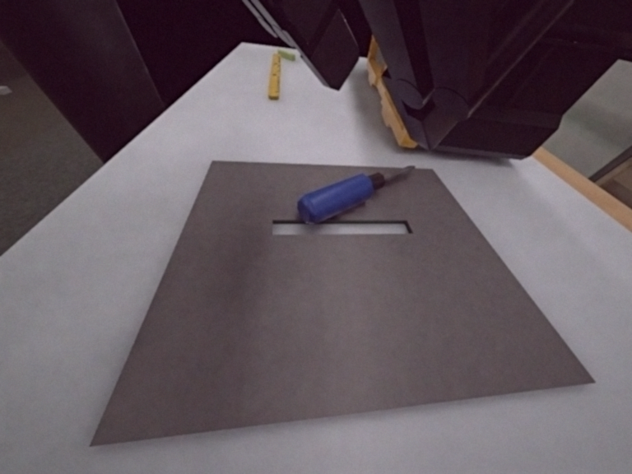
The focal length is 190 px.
Question: Report the depth value at the surface at (346, 257).
[A] 0.250 meters
[B] 0.133 meters
Answer: B

Question: Report the depth value at the rule located at (274, 71).
[A] 0.369 meters
[B] 1.019 meters
[C] 0.614 meters
Answer: A

Question: Report the depth value at the screwdriver grip located at (327, 206).
[A] 0.137 meters
[B] 0.631 meters
[C] 0.228 meters
[D] 0.379 meters
Answer: A

